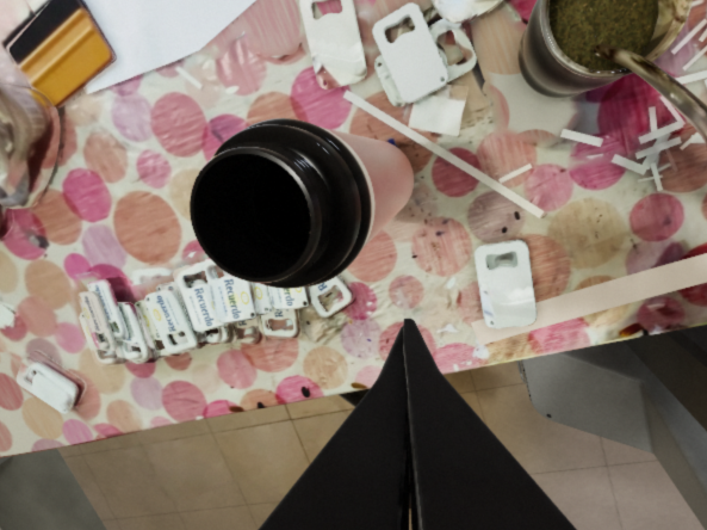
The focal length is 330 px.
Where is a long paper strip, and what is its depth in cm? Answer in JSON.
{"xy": [556, 309], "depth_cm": 32.2}
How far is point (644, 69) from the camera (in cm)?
16.9
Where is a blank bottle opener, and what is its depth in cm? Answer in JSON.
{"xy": [425, 72], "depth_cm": 28.7}
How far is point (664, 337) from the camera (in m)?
0.46
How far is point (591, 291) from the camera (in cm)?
31.3
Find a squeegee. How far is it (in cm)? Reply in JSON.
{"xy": [74, 37], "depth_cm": 32.9}
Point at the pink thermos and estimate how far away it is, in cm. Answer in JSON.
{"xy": [278, 195], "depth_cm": 20.3}
